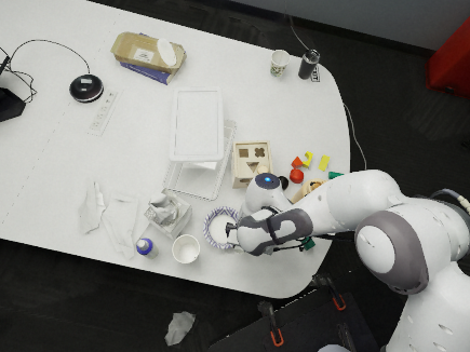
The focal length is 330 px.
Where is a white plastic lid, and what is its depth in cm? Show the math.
Pixel: (206, 121)
Endpoints: (169, 125), (223, 125)
Apparent span = 223 - 169 = 54 px
True span ≈ 20.4 cm
Distance = focal length * true span / apparent span = 330 * 20.4 / 54 = 124.7 cm
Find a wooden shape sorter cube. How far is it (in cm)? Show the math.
Pixel: (241, 152)
Endpoints: (231, 165), (272, 162)
Apparent span = sqrt((272 - 231)^2 + (165 - 162)^2) = 41 px
True span ≈ 14.9 cm
Distance = focal length * true span / apparent span = 330 * 14.9 / 41 = 119.9 cm
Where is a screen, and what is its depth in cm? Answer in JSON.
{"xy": [5, 108], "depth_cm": 130.8}
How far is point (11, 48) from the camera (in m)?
1.480
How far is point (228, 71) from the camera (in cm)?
153.0
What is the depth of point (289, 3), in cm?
247.3
